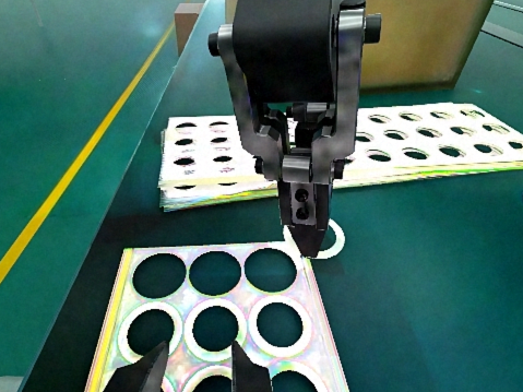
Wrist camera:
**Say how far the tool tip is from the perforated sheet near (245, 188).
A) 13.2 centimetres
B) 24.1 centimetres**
A

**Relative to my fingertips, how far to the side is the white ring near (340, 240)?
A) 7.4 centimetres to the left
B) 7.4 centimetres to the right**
B

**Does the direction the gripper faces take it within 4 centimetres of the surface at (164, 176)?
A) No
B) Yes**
A

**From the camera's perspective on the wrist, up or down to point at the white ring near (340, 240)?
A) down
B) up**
B

